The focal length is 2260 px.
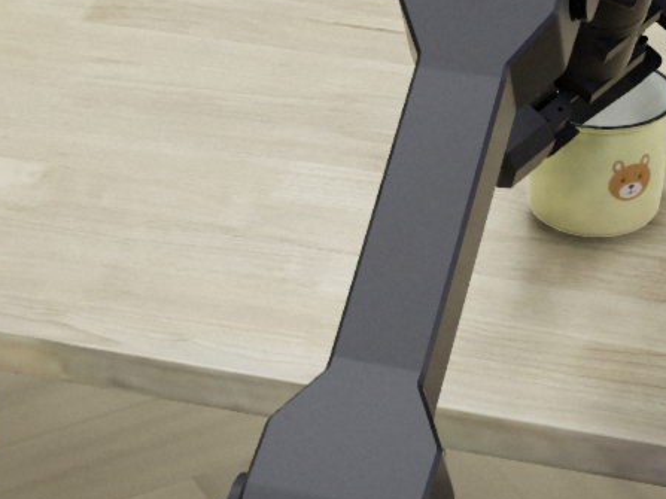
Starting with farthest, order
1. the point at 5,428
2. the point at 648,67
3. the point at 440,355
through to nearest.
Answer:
the point at 5,428 > the point at 648,67 > the point at 440,355

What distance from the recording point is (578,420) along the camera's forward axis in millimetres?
1267

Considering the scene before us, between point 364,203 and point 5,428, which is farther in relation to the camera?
point 5,428

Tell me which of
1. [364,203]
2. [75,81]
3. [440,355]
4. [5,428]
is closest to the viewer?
[440,355]

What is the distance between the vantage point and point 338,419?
84.4cm

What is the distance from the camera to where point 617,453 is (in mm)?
1261

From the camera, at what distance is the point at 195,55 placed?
1639 millimetres

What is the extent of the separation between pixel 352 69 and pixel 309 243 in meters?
0.23

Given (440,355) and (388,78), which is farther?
(388,78)

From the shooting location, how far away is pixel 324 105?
62.06 inches

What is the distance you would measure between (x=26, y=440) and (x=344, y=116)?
0.94m

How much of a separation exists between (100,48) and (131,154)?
0.16 meters

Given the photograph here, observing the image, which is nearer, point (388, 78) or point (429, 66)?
point (429, 66)

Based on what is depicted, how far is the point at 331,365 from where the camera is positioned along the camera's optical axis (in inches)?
33.87

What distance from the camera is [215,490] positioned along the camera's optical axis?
7.595 ft

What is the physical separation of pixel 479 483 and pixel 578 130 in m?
1.04

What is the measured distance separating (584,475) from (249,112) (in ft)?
2.92

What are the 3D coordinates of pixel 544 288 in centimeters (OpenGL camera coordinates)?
(12.9, -2.4, -138.0)

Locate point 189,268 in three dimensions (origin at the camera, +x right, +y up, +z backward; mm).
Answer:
(-89, -12, -1401)

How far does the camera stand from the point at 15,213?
4.780 feet

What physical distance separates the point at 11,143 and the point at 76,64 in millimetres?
118

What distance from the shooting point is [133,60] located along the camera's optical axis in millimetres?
1634

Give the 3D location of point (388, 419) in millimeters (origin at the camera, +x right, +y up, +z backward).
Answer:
(21, -63, -842)
